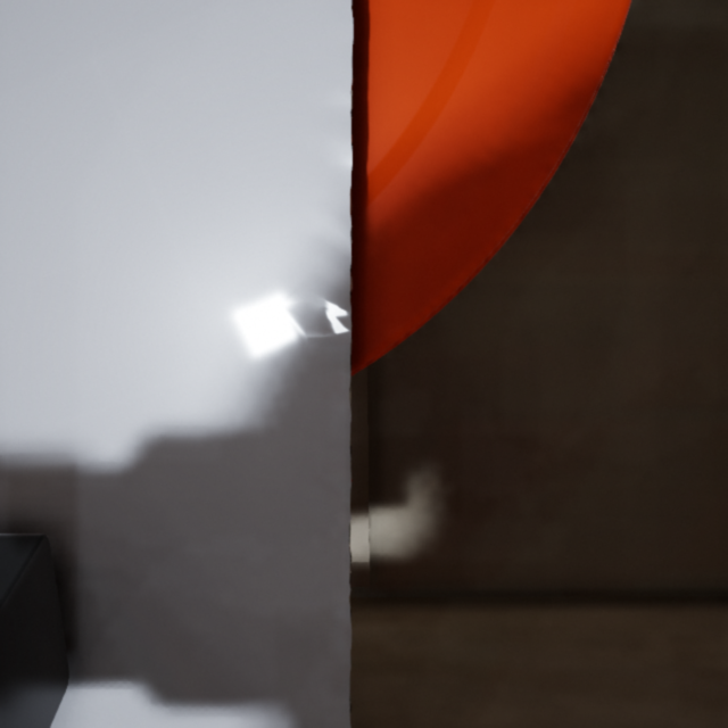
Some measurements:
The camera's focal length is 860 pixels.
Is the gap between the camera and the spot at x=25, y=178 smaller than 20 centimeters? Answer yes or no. yes
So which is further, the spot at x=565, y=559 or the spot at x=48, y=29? the spot at x=565, y=559
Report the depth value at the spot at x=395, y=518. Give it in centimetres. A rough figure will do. 20 centimeters
